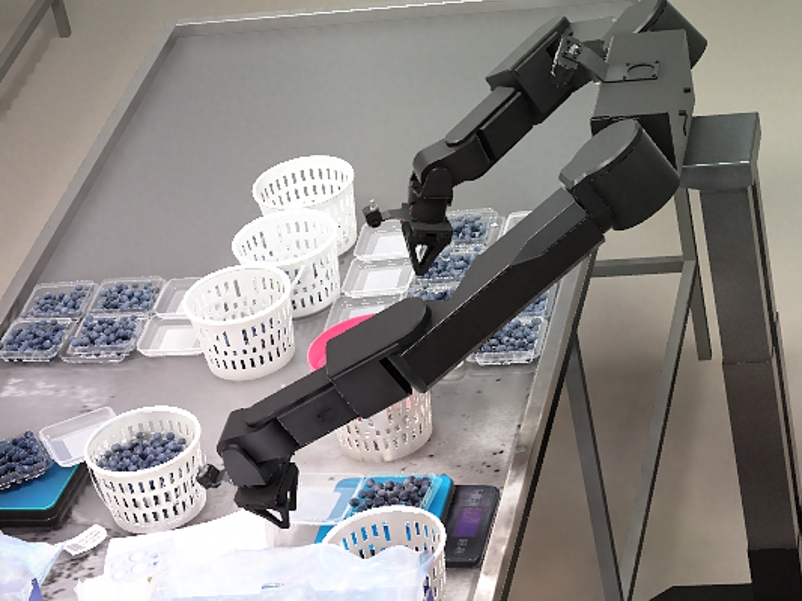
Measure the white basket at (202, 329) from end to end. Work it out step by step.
Physical span: about 15.9 cm
Edges: (194, 328), (291, 316)
Span in pixels = sqrt((291 - 194)^2 + (328 - 316)^2) = 98 px
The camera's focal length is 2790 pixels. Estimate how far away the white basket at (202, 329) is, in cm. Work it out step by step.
Depth = focal length * physical span / span in pixels = 2790 * 15.9 / 98 = 452.7 cm
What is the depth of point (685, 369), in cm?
593.1
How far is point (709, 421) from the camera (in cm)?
575.1
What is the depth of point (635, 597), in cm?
528.5
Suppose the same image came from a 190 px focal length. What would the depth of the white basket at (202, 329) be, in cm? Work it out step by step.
Depth = focal length * physical span / span in pixels = 190 * 15.9 / 98 = 30.8 cm
